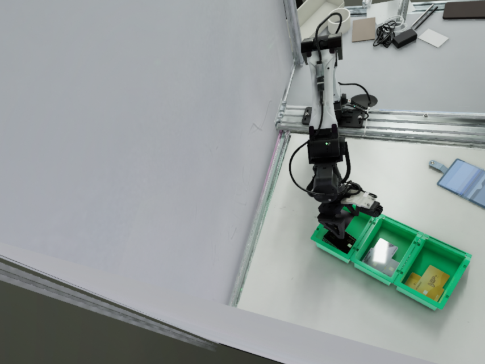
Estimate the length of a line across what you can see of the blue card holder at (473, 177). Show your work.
Real size ≈ 10.2 cm
Endpoints: (459, 196), (474, 165)
Size in the image = √((474 − 459)² + (196 − 165)²) = 34 px
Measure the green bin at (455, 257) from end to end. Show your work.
Real size ≈ 17.2 cm
Endpoints: (415, 299), (447, 244)
Size in the image = √((447 − 415)² + (299 − 244)²) = 64 px
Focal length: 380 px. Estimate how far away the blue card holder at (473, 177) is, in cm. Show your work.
Distance = focal length × real size / size in the image = 380 × 10.2 / 34 = 114.0 cm
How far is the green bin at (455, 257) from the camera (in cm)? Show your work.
Distance = focal length × real size / size in the image = 380 × 17.2 / 64 = 102.1 cm
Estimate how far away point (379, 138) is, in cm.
125.1
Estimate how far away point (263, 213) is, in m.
1.27
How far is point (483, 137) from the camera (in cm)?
112.2
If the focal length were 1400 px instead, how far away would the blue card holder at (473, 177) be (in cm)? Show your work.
Distance = focal length × real size / size in the image = 1400 × 10.2 / 34 = 420.0 cm
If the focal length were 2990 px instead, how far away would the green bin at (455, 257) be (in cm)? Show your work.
Distance = focal length × real size / size in the image = 2990 × 17.2 / 64 = 803.6 cm
